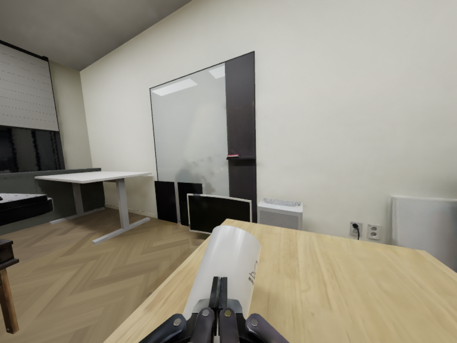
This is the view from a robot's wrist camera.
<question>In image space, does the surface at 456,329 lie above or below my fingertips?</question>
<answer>below</answer>
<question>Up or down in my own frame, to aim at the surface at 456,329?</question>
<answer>down</answer>
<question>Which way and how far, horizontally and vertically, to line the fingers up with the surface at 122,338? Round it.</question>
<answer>5 inches to the left / 4 inches down</answer>
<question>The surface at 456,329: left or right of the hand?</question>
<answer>right</answer>
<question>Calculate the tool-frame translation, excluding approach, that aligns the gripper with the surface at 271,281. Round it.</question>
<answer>4 inches to the right / 3 inches down</answer>
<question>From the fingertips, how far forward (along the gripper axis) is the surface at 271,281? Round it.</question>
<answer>5 inches</answer>
